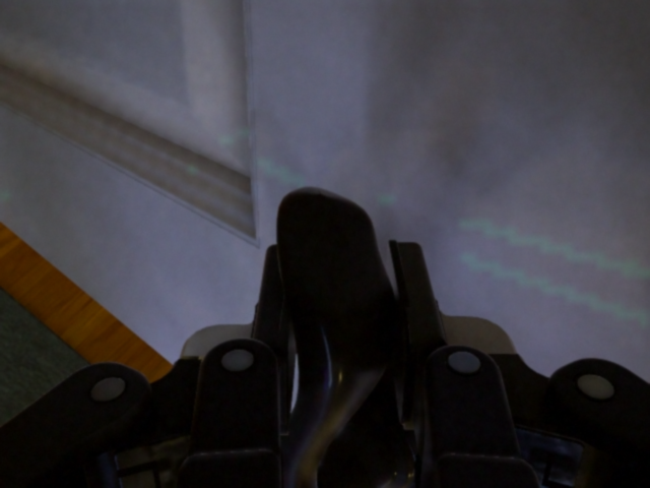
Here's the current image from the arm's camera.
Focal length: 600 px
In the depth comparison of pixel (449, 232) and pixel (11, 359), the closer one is pixel (449, 232).
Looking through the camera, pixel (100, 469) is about 88 millimeters away.
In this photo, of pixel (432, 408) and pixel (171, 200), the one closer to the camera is pixel (432, 408).
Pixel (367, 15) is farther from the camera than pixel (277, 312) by 38 millimeters.
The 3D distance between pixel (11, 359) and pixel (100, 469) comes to 1151 millimeters.
